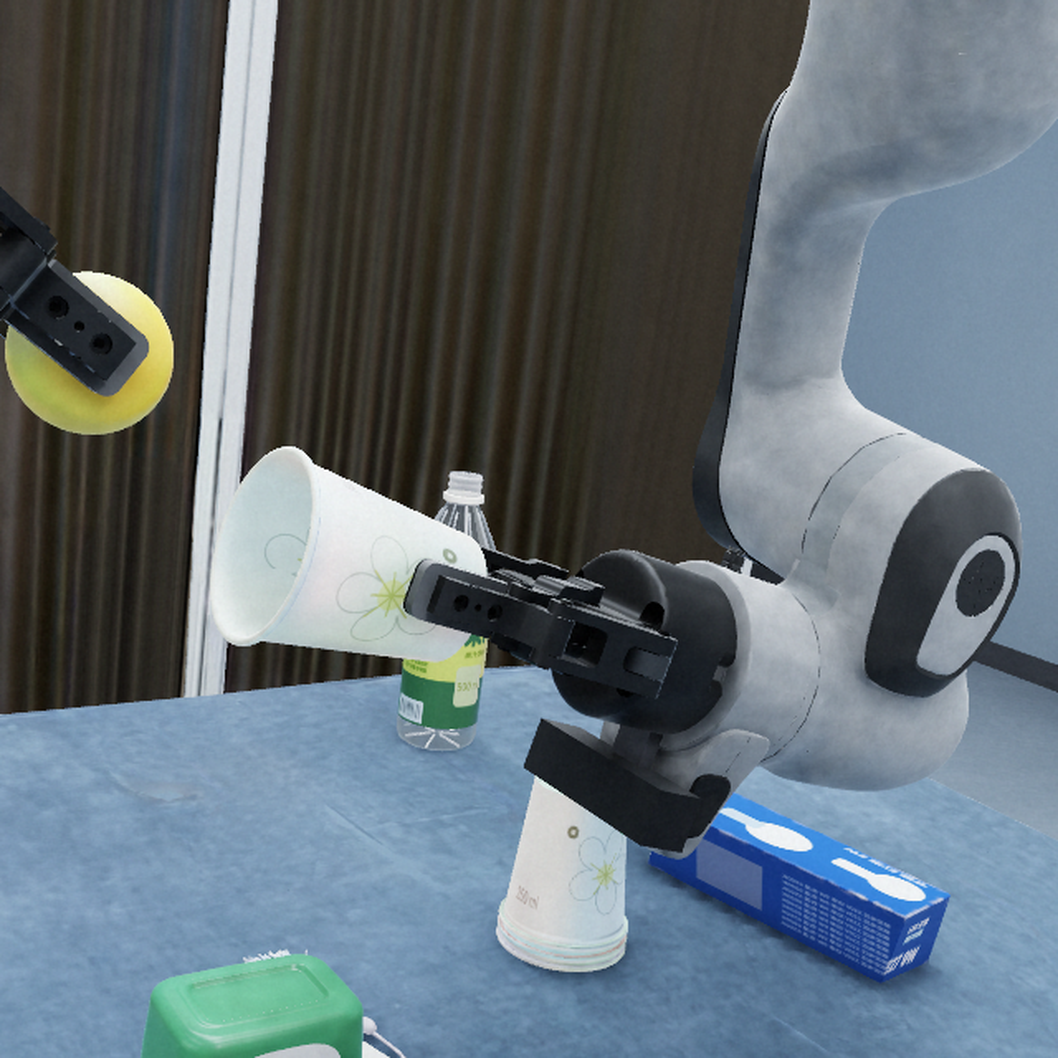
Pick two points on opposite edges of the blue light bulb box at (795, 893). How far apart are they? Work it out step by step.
Real span ~ 6.8 cm
Edge pixels: (777, 930), (825, 835)
Span in the image = sqrt((825 - 777)**2 + (930 - 835)**2) = 106 px
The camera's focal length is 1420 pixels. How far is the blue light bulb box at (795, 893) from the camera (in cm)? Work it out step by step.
Depth = focal length * real span / span in the image = 1420 * 6.8 / 106 = 91.1 cm
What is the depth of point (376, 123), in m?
1.430
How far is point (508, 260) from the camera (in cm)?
149.5
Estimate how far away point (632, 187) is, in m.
1.510
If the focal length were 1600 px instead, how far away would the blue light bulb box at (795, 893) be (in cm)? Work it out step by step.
Depth = focal length * real span / span in the image = 1600 * 6.8 / 106 = 102.6 cm
